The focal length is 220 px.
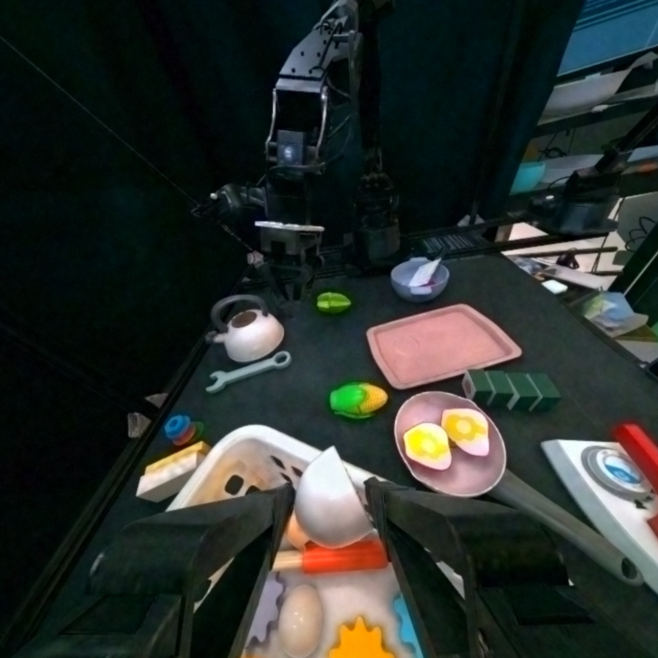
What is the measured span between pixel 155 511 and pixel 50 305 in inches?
11.39

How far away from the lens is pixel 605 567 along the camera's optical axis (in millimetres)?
158

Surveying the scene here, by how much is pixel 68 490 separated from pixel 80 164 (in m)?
0.45

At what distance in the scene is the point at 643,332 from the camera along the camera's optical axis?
779 millimetres

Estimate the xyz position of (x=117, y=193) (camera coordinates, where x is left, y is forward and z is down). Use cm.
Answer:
(35.4, 38.0, -22.6)

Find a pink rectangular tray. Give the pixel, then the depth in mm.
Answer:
(442, 339), 390 mm

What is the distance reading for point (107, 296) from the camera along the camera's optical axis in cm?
34.6

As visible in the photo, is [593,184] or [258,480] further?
[593,184]

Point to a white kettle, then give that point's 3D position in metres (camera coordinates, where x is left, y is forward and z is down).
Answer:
[250, 347], at (0.145, 0.419, 0.037)

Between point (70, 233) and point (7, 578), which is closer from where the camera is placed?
point (7, 578)

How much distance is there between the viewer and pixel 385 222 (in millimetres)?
564

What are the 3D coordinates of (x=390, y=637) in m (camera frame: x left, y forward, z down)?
(-0.050, 0.172, 0.249)

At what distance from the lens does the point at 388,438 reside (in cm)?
28.9

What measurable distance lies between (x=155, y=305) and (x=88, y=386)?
174 millimetres

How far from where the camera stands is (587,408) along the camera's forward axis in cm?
26.6

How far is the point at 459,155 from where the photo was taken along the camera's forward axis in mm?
604

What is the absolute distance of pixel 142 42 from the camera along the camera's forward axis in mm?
470

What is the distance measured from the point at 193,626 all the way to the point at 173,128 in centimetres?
78.9
